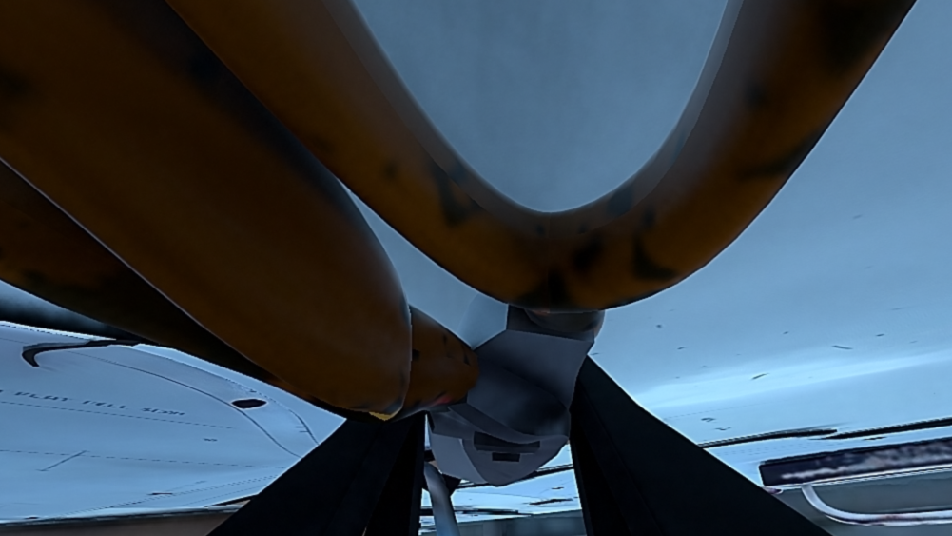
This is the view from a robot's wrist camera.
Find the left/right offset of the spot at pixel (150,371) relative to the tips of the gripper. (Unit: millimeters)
Taken left-right from the claw, the spot at pixel (150,371) is located 120 mm left.
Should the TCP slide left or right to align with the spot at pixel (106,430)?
In this image, the spot at pixel (106,430) sits on the gripper's left.
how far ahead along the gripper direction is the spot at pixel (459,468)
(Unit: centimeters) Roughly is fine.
In the pointing direction, the distance still to close between the jaws and the spot at pixel (459,468) is 4 cm.
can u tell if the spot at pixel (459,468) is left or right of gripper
Measured against the claw, the spot at pixel (459,468) lies left.
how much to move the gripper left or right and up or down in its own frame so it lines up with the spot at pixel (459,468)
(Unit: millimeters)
The sideways and vertical offset from the gripper's axis to the spot at pixel (459,468) is 14 mm left and 87 mm down.
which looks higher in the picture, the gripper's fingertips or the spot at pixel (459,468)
In the picture, the gripper's fingertips appear higher than the spot at pixel (459,468).
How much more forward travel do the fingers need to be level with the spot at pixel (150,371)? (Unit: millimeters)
Measured along the approach axis, the fingertips are short of the spot at pixel (150,371) by 53 mm.
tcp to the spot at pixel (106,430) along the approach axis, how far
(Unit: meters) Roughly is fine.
For the fingertips to be even with the spot at pixel (106,430), the arm must advance 0.09 m.
